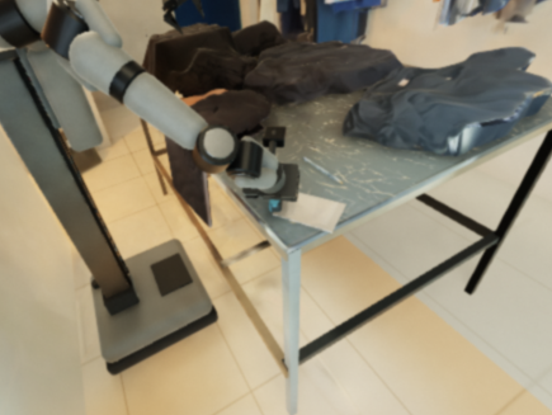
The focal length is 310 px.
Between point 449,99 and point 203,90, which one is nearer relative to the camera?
point 449,99

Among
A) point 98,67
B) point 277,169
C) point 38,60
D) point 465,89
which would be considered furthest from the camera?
point 465,89

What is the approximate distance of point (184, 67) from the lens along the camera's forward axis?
1.295 meters

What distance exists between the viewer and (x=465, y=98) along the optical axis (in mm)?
902

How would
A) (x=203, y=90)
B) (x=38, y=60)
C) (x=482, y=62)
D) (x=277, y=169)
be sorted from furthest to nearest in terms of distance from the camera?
(x=203, y=90) > (x=482, y=62) > (x=38, y=60) > (x=277, y=169)

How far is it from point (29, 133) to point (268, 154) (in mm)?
708

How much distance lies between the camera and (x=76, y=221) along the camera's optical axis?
96.1cm

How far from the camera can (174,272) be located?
1407mm

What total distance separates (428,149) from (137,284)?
1.241 m

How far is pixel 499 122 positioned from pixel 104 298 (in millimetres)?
1404

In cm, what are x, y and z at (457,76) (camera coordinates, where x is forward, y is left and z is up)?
(99.7, -51.9, 39.0)

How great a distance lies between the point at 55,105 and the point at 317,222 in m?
0.730

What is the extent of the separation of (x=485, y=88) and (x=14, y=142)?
1.285m

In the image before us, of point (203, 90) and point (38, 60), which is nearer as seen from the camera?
point (38, 60)

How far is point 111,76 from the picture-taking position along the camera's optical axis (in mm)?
390

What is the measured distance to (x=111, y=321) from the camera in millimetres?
1224

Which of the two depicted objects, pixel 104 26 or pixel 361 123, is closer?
pixel 104 26

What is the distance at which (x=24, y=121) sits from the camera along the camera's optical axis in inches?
28.61

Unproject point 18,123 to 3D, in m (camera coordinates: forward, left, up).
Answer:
(0.721, 0.693, 0.224)

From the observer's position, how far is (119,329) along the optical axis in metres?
1.201

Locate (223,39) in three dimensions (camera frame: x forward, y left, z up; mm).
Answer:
(1344, 245, 759)

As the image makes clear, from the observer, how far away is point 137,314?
1253mm

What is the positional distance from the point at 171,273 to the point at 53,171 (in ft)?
2.365
